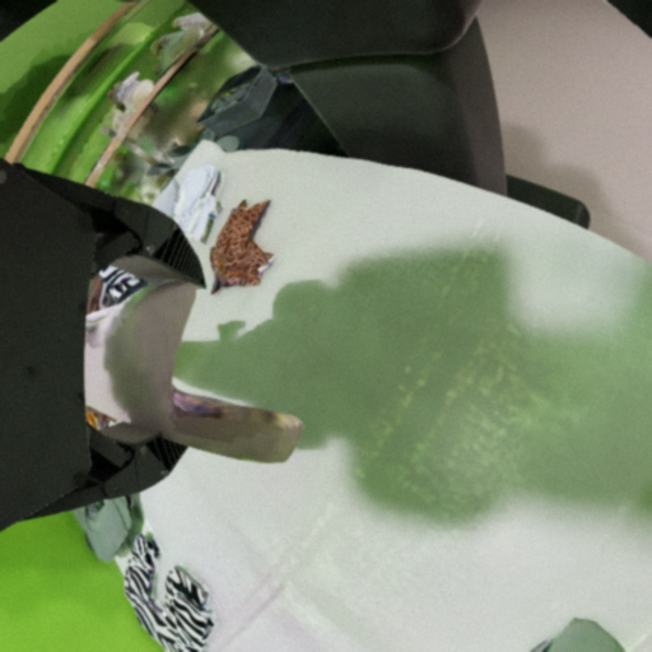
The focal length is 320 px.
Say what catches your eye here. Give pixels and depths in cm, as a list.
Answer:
- wooden shoe rack (33,121): 31.6 cm
- off-white shoe (130,359): 12.1 cm
- brown patterned cloth (255,259): 30.0 cm

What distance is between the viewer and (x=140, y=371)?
0.402 ft

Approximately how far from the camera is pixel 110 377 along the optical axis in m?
0.124

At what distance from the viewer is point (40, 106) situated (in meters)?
0.309

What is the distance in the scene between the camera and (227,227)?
33.6 centimetres

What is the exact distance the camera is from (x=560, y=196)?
59.1cm

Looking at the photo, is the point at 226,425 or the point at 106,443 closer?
the point at 106,443

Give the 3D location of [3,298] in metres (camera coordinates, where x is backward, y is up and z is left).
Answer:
(-0.042, 0.006, 0.069)

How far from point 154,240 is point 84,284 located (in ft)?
0.183

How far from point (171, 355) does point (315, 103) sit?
0.298m

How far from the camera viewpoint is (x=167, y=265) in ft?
0.426

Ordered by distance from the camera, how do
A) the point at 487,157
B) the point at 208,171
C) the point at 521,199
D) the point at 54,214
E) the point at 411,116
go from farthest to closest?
the point at 521,199 > the point at 208,171 > the point at 487,157 > the point at 411,116 > the point at 54,214

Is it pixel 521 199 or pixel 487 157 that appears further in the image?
pixel 521 199

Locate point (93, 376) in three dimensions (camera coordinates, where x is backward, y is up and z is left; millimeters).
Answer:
(-126, -25, 114)

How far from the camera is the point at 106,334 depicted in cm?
12.4

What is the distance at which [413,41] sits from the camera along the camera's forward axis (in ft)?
0.474

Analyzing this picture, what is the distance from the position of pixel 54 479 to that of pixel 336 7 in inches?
10.77
